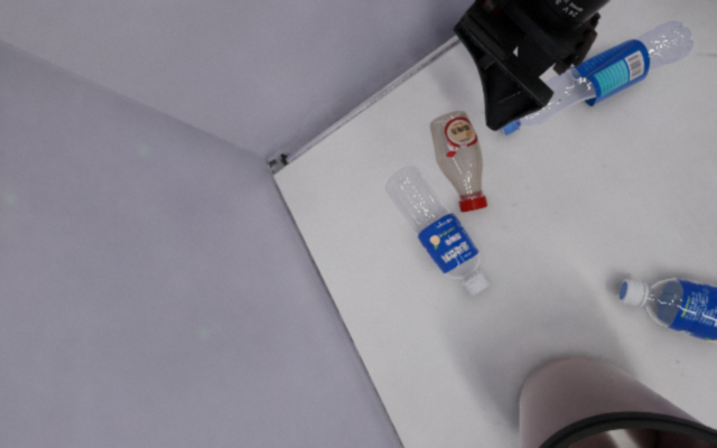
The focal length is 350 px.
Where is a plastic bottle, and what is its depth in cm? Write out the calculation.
Position in the image: (425, 204)
Edges: (397, 170), (473, 280)
Apparent size = sqrt((473 - 397)**2 + (280 - 170)**2) = 134 px
True size ~ 19.3 cm
Distance from the camera = focal length * true size / apparent size = 350 * 19.3 / 134 = 50.4 cm
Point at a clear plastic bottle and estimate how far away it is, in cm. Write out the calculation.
Position in the image: (461, 171)
Edges: (448, 113), (470, 202)
Apparent size = sqrt((470 - 448)**2 + (202 - 113)**2) = 92 px
True size ~ 13.3 cm
Distance from the camera = focal length * true size / apparent size = 350 * 13.3 / 92 = 50.6 cm
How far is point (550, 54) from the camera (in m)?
0.29
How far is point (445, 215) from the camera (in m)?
0.51
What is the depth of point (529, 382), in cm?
47.5
